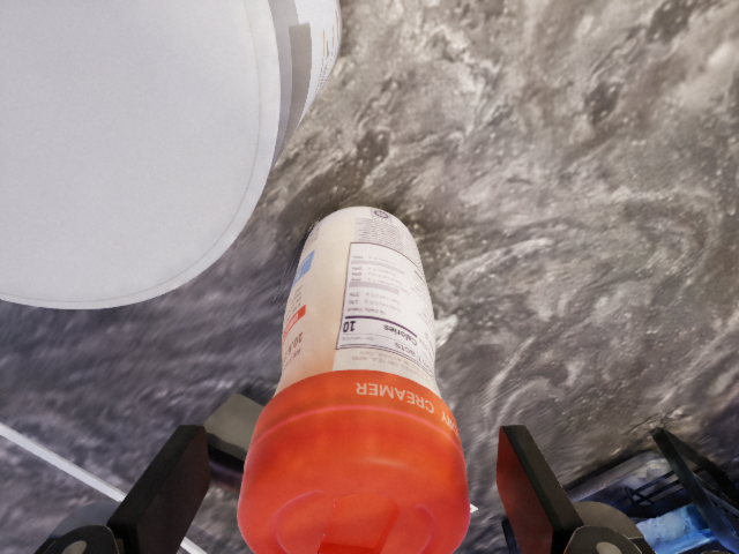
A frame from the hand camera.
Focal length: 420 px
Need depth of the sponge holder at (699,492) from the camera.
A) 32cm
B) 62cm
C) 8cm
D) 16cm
A
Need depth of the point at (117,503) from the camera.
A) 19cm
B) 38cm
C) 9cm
C
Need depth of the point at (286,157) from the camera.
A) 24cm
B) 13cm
A
